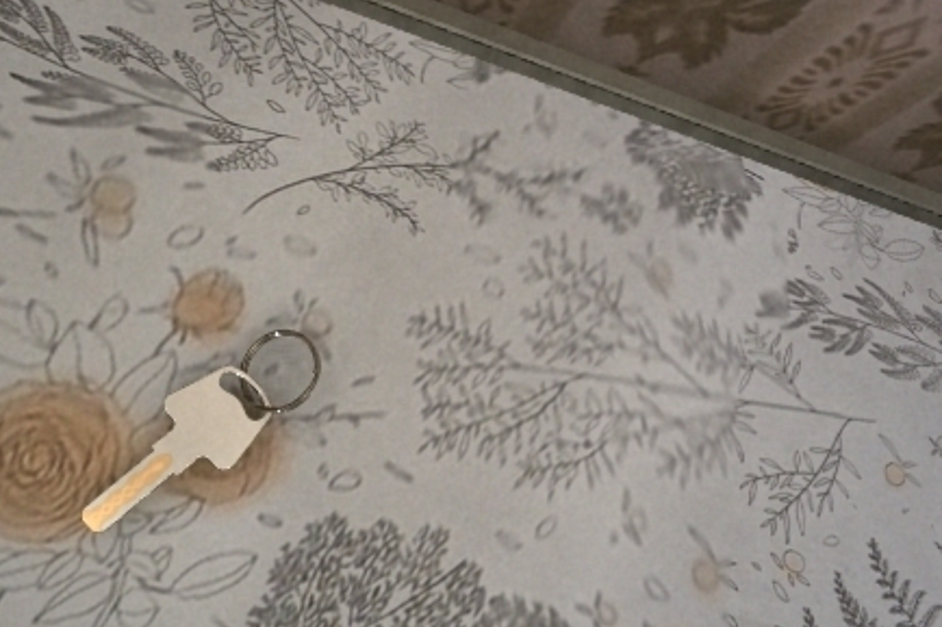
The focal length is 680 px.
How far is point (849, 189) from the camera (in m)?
0.300
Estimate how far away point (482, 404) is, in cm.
19.8
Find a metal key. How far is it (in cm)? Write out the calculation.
Location: (205, 408)
Opposite edges: (173, 392), (221, 470)
Size in the image = sqrt((221 - 173)^2 + (470 - 392)^2) = 92 px
Real size: about 2.3 cm
Depth = focal length * real size / size in the image = 680 * 2.3 / 92 = 17.0 cm
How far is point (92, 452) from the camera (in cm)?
16.6
